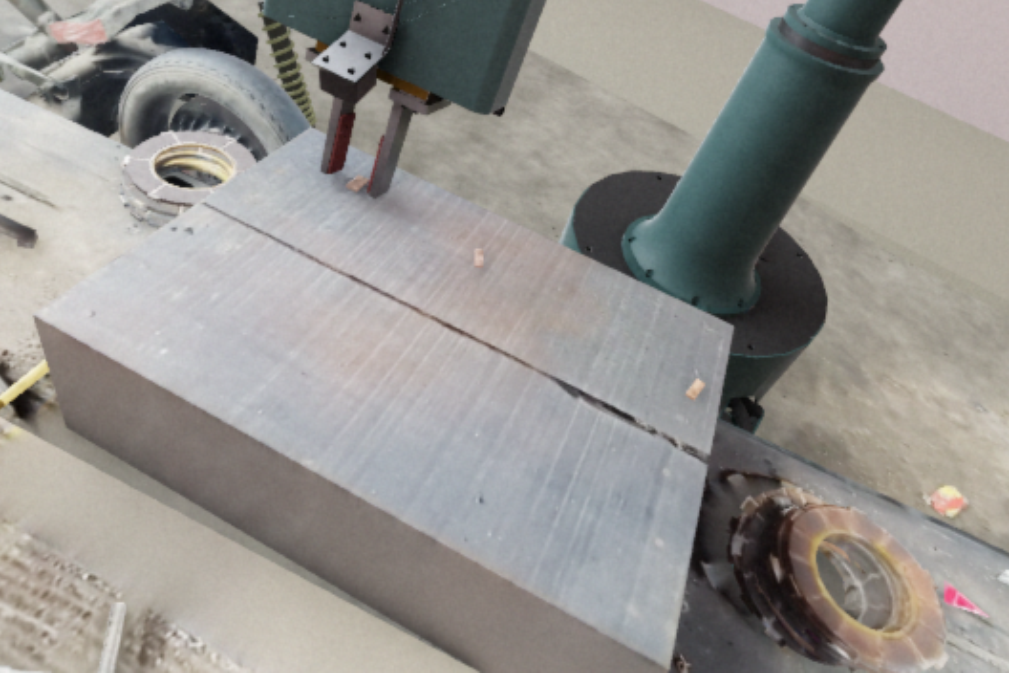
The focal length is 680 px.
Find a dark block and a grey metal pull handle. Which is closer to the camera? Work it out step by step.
Dark block: at (560, 433), depth: about 34.5 cm
Grey metal pull handle: at (10, 230), depth: about 46.0 cm
Compare the depths: 34.5 < 46.0
Answer: dark block
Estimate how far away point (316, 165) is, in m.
0.456
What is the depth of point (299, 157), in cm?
45.8
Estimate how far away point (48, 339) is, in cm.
33.1
